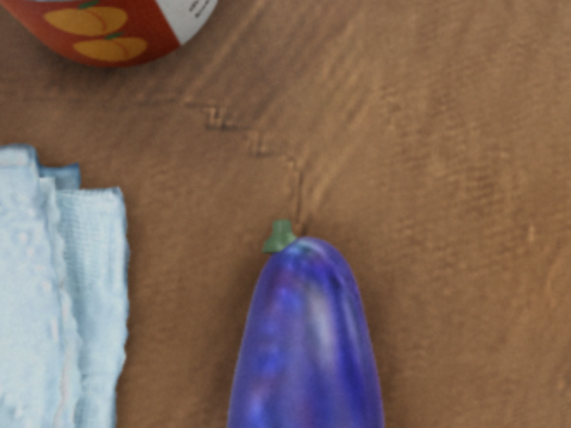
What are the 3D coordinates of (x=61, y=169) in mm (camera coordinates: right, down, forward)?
(-64, -13, 223)

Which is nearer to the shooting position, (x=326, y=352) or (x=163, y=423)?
(x=326, y=352)

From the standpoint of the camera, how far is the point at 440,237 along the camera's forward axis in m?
0.219

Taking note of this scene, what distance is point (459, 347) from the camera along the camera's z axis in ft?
0.705

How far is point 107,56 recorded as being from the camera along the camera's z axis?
0.709ft

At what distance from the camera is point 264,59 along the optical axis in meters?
0.227

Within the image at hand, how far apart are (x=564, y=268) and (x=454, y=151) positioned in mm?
46

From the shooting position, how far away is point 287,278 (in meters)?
0.192

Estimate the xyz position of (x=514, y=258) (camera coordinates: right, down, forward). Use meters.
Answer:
(0.067, 0.012, 0.217)

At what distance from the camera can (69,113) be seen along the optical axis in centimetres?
22.7

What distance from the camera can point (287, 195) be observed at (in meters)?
0.222

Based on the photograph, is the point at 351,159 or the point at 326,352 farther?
the point at 351,159

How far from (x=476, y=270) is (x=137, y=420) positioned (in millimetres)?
103

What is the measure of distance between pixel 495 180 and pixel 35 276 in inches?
5.24

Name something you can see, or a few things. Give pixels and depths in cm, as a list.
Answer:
- purple eggplant (283, 371): 18.1 cm

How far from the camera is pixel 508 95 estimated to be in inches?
8.75

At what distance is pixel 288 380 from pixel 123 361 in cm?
5.8
